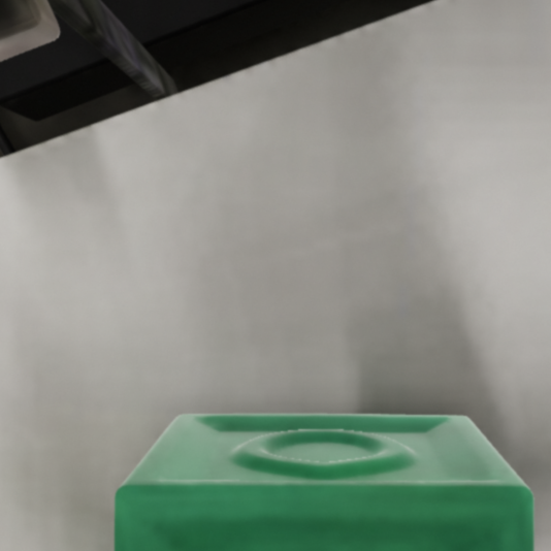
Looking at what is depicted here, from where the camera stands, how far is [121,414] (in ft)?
0.679

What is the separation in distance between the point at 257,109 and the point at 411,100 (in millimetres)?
33

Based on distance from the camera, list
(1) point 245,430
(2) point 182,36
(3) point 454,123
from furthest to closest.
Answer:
(2) point 182,36
(3) point 454,123
(1) point 245,430

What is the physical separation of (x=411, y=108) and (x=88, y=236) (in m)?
0.074

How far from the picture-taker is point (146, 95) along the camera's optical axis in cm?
81.9

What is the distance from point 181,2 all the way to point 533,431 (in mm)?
472

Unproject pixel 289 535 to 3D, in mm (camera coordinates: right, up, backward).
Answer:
(2, -33, -123)

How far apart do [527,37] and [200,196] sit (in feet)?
0.255

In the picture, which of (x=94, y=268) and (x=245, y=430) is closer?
(x=245, y=430)

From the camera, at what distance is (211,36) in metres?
0.648

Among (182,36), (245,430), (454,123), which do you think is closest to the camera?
(245,430)

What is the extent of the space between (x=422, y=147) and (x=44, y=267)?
0.278 feet

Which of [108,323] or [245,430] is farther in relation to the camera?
[108,323]

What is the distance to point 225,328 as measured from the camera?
0.673ft

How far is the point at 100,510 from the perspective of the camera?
20.8 centimetres

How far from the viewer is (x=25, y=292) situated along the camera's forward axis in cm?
20.7

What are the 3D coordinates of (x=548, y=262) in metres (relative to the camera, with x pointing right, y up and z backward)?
(0.058, 0.003, -0.201)

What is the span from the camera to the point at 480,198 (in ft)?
0.661

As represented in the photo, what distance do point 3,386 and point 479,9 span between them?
13.0 centimetres

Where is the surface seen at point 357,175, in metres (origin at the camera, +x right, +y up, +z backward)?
(0.018, 0.021, -0.203)

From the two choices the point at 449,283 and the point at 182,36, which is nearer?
the point at 449,283

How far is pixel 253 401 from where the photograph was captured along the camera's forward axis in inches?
8.08

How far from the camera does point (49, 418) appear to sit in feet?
0.681
